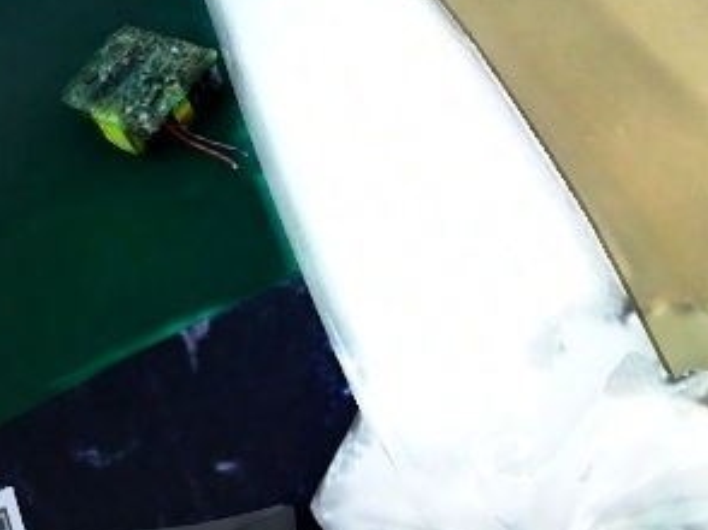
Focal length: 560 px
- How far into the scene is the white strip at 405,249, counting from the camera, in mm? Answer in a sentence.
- The white strip at 405,249 is at a depth of 126 mm.
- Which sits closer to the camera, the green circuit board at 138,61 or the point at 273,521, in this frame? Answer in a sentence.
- Looking at the green circuit board at 138,61 and the point at 273,521, what sits nearer the lens is the point at 273,521.
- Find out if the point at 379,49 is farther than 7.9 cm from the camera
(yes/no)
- Yes.
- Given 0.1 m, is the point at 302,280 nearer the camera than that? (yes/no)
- No.
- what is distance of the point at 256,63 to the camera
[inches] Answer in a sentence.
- Relative to the camera, the point at 256,63 sits at a depth of 6.1 in.
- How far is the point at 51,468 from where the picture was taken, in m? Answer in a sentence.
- Relative to the camera, the point at 51,468 sits at a depth of 0.134 m.
